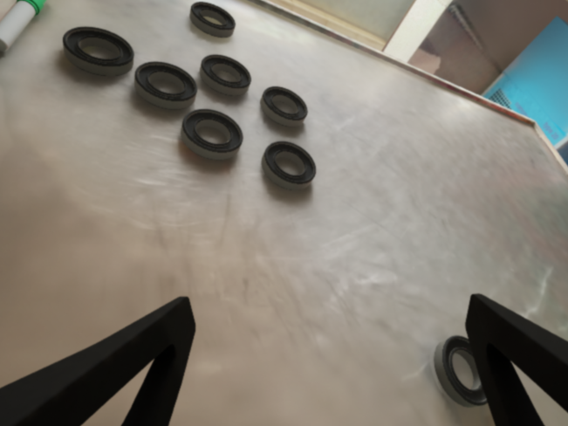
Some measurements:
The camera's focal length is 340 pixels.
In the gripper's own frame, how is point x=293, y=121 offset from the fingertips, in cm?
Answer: 5.3 left, 3.2 down and 43.5 forward
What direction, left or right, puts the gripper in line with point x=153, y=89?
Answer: left
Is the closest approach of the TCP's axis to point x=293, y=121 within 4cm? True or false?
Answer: false
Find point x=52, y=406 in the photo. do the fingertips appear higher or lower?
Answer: higher
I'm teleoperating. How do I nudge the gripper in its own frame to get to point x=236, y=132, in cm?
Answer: 12.1 left, 3.0 down and 36.0 forward
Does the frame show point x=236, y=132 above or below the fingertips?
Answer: above
